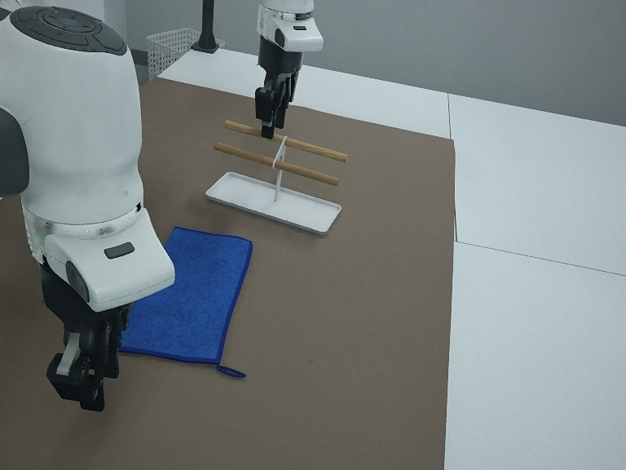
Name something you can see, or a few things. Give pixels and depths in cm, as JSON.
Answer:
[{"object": "white towel rack", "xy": [280, 210], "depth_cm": 116.0}]

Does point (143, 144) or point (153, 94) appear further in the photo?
point (153, 94)

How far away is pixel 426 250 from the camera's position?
112.4 cm

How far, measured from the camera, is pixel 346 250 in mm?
1088

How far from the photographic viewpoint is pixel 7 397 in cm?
74.6

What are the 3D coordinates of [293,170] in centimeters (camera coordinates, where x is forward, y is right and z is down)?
(108.5, -3.4, -11.5)

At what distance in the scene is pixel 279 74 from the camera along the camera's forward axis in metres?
1.026

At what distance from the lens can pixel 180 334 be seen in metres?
0.860

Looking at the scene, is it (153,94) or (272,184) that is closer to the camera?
(272,184)

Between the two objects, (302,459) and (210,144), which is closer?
(302,459)

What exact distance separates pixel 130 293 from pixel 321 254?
0.651 m

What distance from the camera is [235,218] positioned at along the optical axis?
3.691ft

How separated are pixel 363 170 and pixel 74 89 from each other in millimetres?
992

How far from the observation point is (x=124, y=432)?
72.8 centimetres

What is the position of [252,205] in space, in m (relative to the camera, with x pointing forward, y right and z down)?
(1.163, -0.115, -0.056)

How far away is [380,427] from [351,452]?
0.183ft

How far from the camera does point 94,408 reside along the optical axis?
0.578 meters

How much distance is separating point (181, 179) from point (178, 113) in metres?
0.300
